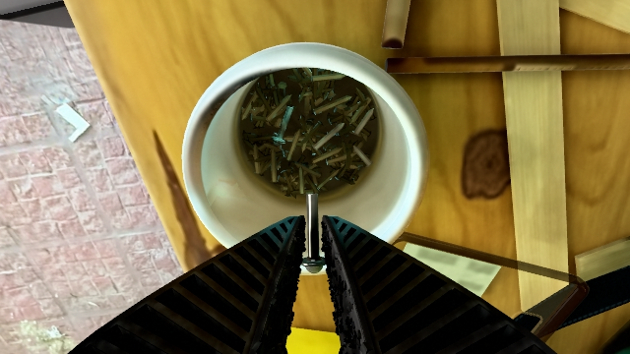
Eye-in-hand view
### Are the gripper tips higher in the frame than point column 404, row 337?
Yes.

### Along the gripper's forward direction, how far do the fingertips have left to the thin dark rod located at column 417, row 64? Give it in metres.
Still 0.107 metres.

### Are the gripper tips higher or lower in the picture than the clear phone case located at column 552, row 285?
In the picture, the gripper tips appear higher than the clear phone case located at column 552, row 285.

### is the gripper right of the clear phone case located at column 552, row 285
no

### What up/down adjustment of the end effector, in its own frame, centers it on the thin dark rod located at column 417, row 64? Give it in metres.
Move 0.029 metres up.

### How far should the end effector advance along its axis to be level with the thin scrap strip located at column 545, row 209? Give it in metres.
Approximately 0.104 metres.

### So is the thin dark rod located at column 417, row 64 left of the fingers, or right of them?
That's right.

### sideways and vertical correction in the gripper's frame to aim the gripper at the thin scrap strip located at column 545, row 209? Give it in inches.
Move the gripper 6.5 inches to the right and 2.7 inches down.

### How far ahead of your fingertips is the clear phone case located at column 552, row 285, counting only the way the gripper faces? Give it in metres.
0.094 metres.

